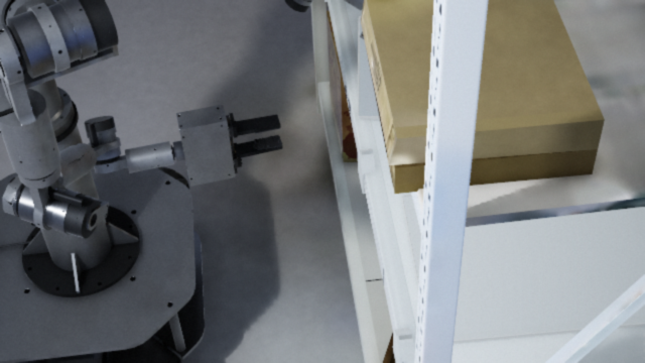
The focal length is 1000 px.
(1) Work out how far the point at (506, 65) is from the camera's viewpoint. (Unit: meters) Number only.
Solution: 1.15
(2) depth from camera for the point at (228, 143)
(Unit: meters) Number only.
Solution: 1.76
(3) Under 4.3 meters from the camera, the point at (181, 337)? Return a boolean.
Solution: True
